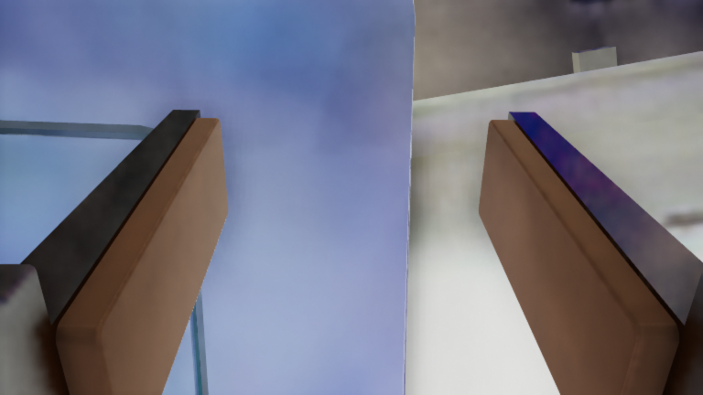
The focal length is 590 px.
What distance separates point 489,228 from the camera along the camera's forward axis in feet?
0.269

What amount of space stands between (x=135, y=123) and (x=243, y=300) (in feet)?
0.117

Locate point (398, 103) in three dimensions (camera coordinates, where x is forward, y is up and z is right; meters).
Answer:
(0.093, 0.015, 0.007)

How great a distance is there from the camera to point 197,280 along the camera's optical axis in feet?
0.225

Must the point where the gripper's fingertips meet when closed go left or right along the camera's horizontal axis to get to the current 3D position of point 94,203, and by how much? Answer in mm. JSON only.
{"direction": "left", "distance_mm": 25}

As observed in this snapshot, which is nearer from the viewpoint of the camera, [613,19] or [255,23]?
[255,23]

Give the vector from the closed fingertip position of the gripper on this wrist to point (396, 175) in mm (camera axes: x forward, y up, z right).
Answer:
(10, -1, 7)

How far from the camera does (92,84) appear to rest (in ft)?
0.327

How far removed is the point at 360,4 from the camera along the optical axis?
0.090 metres

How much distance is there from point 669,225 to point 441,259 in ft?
0.124

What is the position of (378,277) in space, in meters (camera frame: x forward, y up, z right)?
(0.100, -0.014, 0.005)

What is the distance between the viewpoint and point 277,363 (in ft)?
0.353

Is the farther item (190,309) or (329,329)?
(329,329)

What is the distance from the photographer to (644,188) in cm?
9.8

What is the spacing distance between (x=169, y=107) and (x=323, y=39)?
1.12 inches

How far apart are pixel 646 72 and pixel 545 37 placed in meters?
0.721

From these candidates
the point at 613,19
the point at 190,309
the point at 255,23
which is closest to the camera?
the point at 190,309

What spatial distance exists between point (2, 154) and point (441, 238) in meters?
0.080

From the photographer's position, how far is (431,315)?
108 mm

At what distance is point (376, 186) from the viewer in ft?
0.317

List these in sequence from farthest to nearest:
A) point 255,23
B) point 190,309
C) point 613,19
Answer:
1. point 613,19
2. point 255,23
3. point 190,309

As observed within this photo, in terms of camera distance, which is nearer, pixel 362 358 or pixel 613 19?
pixel 362 358

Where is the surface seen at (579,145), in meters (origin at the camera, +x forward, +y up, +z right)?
(0.101, 0.009, 0.039)

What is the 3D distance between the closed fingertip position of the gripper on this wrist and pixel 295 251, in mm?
24

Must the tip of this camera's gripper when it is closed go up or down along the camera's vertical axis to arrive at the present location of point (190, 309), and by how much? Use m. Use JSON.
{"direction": "down", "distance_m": 0.017}

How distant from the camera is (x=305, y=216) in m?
0.100

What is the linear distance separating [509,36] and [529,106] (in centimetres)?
72.2
